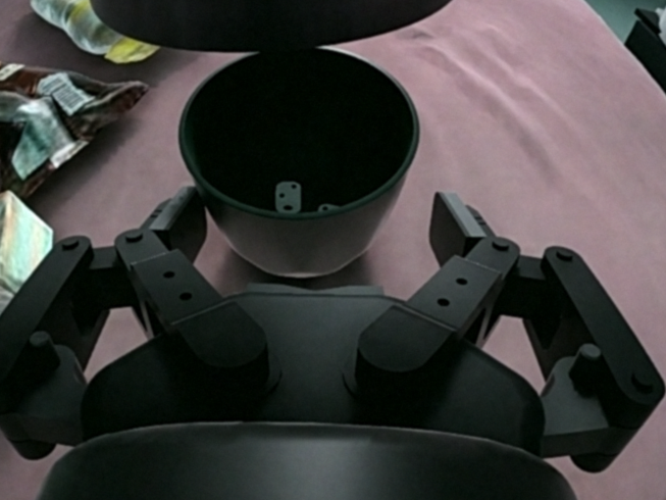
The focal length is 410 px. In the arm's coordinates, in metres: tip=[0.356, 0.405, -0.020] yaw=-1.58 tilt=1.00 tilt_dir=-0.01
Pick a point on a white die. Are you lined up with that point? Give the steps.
White die: at (283, 201)
Going straight down, the gripper lands at: (317, 236)
Offset right in the image ≈ -0.015 m
Offset up in the image ≈ 0.012 m
Image right, in the arm's axes = (cos(yaw), sin(yaw)) = (cos(-1.58), sin(-1.58)) = (-0.009, -1.000)
Image up, in the arm's axes = (-sin(yaw), cos(yaw)) = (1.000, -0.009)
Move = offset right · image right + offset up · image up = -0.015 · (-0.009, -1.000) + 0.012 · (1.000, -0.009) = (0.012, 0.015) m
Goal = tip + move = (0.356, 0.405) + (0.012, 0.015) = (0.368, 0.420) m
Length of the move = √(0.012² + 0.015²) = 0.019 m
Lined up (within 0.02 m)? 0.019 < 0.02, so yes
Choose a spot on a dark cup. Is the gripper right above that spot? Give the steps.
Dark cup: at (235, 166)
Going straight down, the gripper lands at: (317, 236)
Offset right in the image ≈ -0.037 m
Offset up in the image ≈ 0.023 m
Image right, in the arm's axes = (cos(yaw), sin(yaw)) = (cos(-1.58), sin(-1.58)) = (-0.009, -1.000)
Image up, in the arm's axes = (-sin(yaw), cos(yaw)) = (1.000, -0.009)
Move = offset right · image right + offset up · image up = -0.037 · (-0.009, -1.000) + 0.023 · (1.000, -0.009) = (0.023, 0.037) m
Goal = tip + move = (0.356, 0.405) + (0.023, 0.037) = (0.379, 0.442) m
Length of the move = √(0.023² + 0.037²) = 0.044 m
Lined up (within 0.02 m)? 0.044 ≥ 0.02, so no
